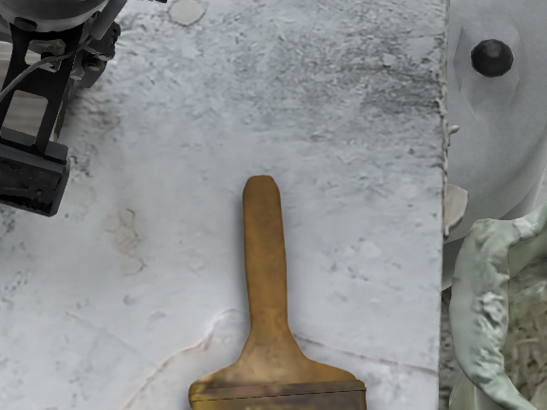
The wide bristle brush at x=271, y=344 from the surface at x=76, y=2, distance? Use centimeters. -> 22.8 cm
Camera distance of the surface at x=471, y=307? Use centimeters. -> 113.2 cm
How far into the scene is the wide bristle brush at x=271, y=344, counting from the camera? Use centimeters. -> 70.9 cm
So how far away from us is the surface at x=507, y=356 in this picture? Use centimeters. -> 124.2 cm
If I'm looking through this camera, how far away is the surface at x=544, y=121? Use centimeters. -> 139.1 cm
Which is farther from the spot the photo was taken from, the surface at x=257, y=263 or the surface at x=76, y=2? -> The surface at x=257, y=263
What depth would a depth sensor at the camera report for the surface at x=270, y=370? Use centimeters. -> 70.0 cm
